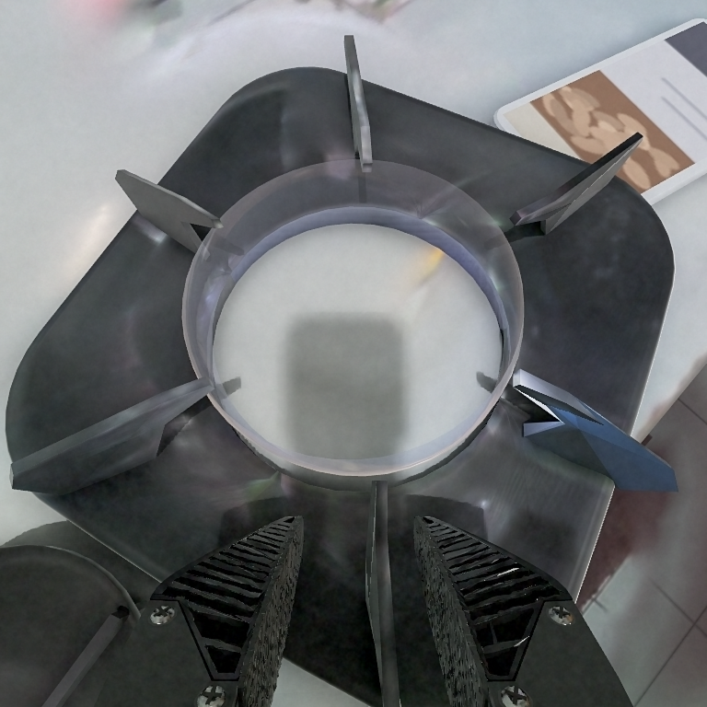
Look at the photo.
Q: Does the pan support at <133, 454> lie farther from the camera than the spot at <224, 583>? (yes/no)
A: yes
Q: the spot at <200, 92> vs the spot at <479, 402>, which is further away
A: the spot at <200, 92>
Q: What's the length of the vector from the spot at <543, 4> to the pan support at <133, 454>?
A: approx. 34.0 cm
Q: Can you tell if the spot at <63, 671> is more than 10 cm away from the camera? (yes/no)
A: yes
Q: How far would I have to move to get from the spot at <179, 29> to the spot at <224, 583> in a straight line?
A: approx. 30.8 cm
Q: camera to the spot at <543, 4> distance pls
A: approx. 28.4 cm
